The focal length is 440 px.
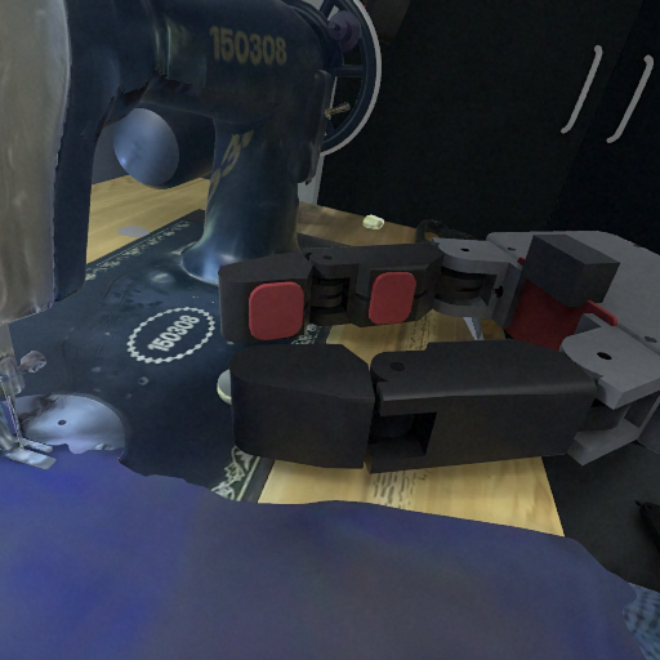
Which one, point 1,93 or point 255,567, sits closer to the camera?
point 1,93

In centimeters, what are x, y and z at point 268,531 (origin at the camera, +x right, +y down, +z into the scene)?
(-2.2, 7.3, 16.1)

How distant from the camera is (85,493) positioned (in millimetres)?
161

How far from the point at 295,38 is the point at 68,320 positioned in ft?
0.690

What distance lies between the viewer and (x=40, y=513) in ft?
0.488

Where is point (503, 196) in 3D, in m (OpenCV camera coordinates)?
(0.373, -0.287, 0.956)

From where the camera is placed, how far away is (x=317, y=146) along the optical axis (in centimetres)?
32.5

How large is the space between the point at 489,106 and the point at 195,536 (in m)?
0.964

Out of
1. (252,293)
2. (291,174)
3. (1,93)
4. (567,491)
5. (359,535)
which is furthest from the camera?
(567,491)

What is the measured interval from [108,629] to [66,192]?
12.2cm

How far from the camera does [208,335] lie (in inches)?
10.55

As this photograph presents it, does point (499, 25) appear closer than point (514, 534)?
No

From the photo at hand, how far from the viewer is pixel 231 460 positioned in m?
0.189

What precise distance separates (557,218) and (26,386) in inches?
40.09

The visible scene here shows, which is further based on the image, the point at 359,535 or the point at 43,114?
the point at 359,535

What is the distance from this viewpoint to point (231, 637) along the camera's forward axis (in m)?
0.128

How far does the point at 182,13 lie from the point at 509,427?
0.204 m

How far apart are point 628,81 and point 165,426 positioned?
1021 mm

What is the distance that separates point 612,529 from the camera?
667mm

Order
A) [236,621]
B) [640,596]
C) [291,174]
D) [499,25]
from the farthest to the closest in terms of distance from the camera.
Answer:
[499,25], [640,596], [291,174], [236,621]

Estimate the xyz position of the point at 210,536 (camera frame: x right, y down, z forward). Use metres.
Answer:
(-0.042, 0.072, 0.155)

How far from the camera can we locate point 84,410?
19.9 cm

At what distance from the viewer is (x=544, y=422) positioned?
0.590 feet
